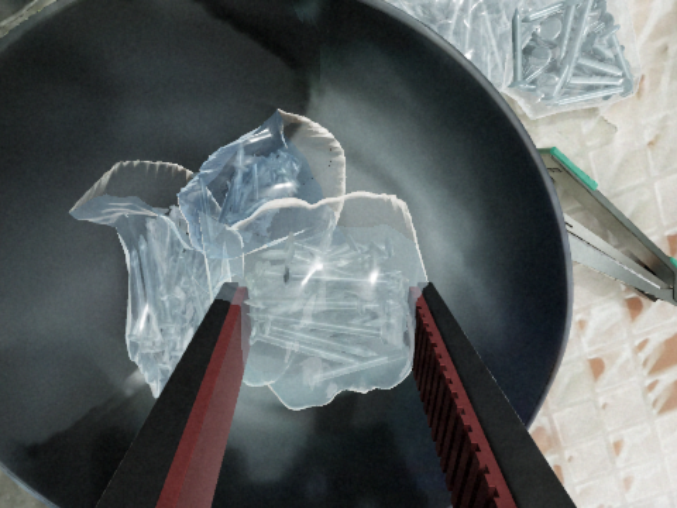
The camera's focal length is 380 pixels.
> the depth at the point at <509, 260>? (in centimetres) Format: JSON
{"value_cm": 14.6}
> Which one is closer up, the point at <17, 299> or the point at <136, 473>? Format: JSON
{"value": "point at <136, 473>"}
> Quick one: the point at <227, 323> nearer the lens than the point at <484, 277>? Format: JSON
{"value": true}
